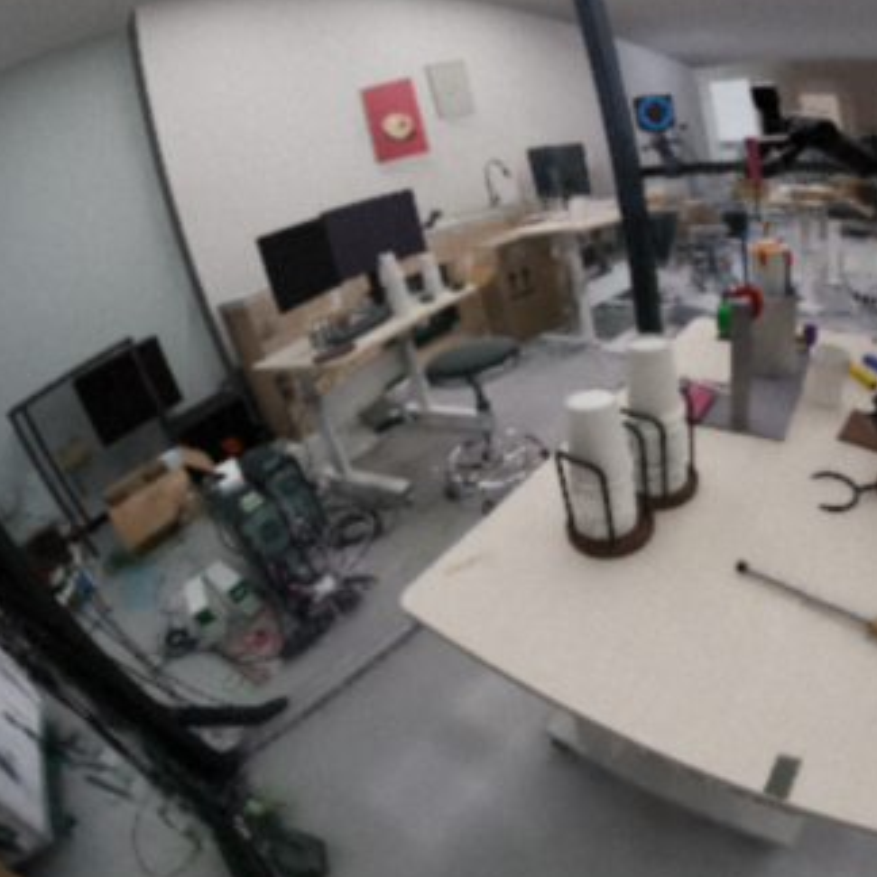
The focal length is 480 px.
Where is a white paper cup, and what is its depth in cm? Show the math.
Location: (607, 439)
Endpoints: (568, 442), (624, 430)
Size in the image = sqrt((624 - 568)**2 + (442 - 430)**2) = 57 px
True size ~ 5.9 cm
Distance = focal length * true size / size in the image = 480 * 5.9 / 57 = 49.7 cm
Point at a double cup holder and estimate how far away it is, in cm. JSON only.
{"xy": [591, 545], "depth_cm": 53.3}
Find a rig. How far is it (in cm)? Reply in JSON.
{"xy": [743, 404], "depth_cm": 64.8}
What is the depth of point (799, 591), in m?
0.397
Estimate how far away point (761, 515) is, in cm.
51.5
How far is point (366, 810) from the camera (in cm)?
79.7
